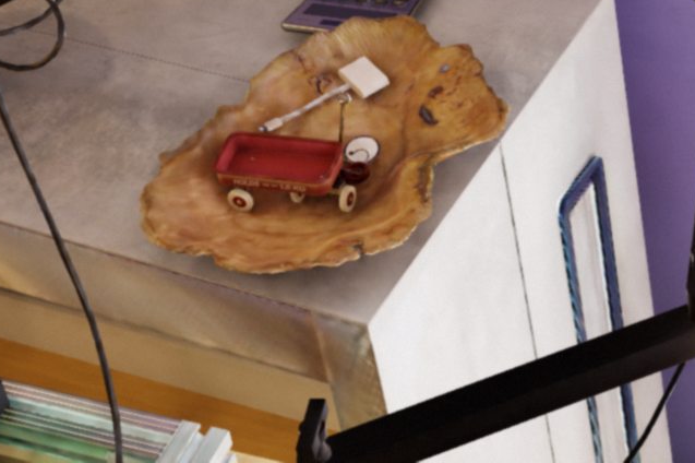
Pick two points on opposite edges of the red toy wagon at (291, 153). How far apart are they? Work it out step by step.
Real size ≈ 10.4 cm
Opposite edges: (216, 157), (344, 151)
Size in pixels = √((344 - 216)² + (157 - 151)²) = 128 px
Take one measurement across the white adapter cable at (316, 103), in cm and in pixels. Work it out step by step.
Real size ≈ 11.0 cm
Opposite edges: (267, 131), (378, 69)
Size in pixels = √((378 - 267)² + (131 - 69)²) = 127 px
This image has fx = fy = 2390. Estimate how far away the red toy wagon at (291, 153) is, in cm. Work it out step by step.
Depth = focal length · real size / size in pixels = 2390 · 10.4 / 128 = 194.2 cm
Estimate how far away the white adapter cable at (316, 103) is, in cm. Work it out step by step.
Depth = focal length · real size / size in pixels = 2390 · 11.0 / 127 = 207.0 cm
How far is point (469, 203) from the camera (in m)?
1.926
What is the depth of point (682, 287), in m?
2.367
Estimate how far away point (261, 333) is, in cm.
188.1
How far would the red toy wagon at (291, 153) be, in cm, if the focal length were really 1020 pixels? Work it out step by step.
Depth = focal length · real size / size in pixels = 1020 · 10.4 / 128 = 82.9 cm
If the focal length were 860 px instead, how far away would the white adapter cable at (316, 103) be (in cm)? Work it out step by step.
Depth = focal length · real size / size in pixels = 860 · 11.0 / 127 = 74.5 cm
